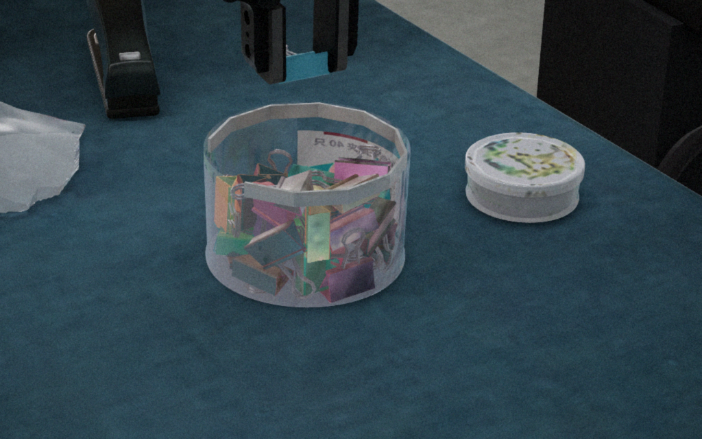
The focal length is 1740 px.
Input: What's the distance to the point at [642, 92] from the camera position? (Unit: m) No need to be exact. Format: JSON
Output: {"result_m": 1.16}
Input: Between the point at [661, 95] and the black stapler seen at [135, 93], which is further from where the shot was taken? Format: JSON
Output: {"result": "point at [661, 95]"}
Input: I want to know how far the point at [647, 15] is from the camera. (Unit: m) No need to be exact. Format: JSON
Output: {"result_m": 1.14}
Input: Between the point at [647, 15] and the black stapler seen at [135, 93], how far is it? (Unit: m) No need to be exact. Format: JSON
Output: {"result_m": 0.36}
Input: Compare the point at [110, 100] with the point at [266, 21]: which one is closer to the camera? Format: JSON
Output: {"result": "point at [266, 21]"}
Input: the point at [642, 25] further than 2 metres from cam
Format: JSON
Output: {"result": false}
